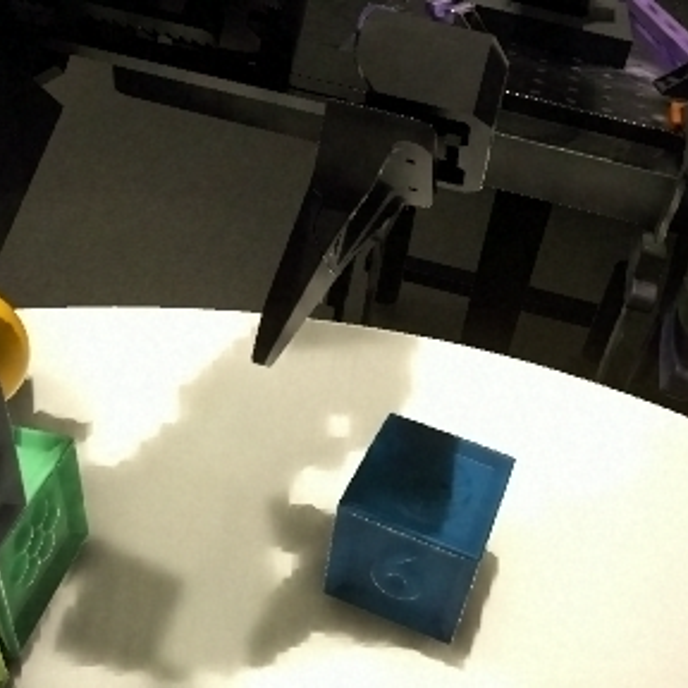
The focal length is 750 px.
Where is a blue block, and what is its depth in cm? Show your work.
Position in the image: (443, 529)
Edge pixels: (379, 615), (445, 432)
Size in the image = sqrt((445 - 379)^2 + (615 - 432)^2) = 195 px
Real size: about 7.5 cm
Distance from the camera = focal length * real size / size in the image = 750 * 7.5 / 195 = 28.8 cm
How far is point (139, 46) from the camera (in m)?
0.22
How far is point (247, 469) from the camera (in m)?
0.34
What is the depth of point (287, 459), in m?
0.34
